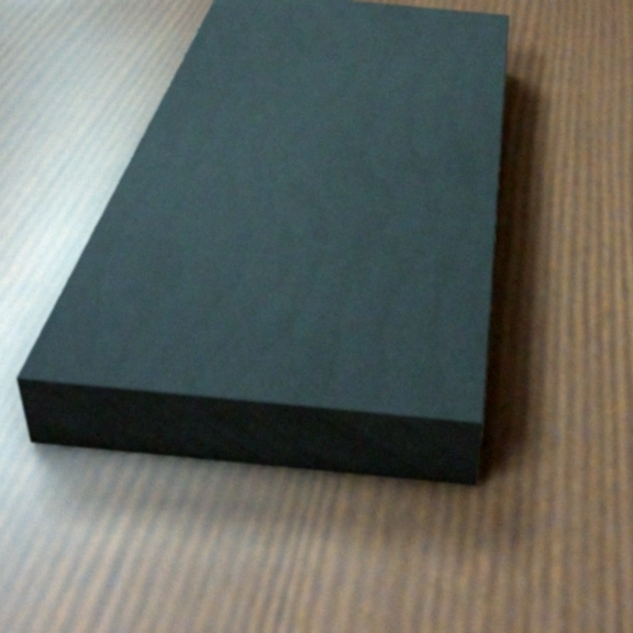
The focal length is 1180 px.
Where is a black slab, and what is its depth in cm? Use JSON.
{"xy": [230, 262], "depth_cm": 17.3}
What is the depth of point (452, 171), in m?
0.196
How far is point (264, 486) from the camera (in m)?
0.156
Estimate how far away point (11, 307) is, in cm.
18.1
